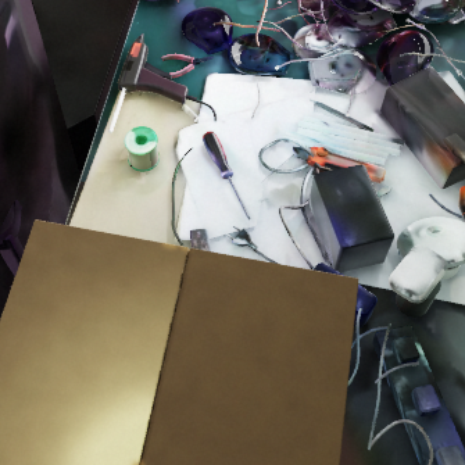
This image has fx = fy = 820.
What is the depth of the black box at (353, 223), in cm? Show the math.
Real span ~ 15.7 cm
Edge pixels: (333, 169), (369, 266)
Apparent span = sqrt((369 - 333)**2 + (266 - 169)**2) = 103 px
Depth = focal length * real span / apparent span = 820 * 15.7 / 103 = 125.0 cm
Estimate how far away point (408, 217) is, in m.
1.30
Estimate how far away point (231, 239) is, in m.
1.32
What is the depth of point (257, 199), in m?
1.35
